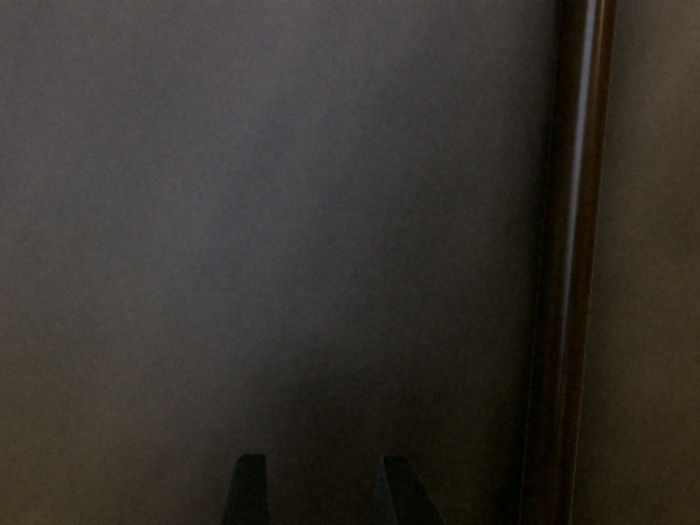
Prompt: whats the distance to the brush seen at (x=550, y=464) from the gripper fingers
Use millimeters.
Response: Approx. 50 mm

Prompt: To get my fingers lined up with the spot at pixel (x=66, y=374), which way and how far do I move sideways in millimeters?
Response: Left by 39 mm

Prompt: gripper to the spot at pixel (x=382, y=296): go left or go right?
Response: Right

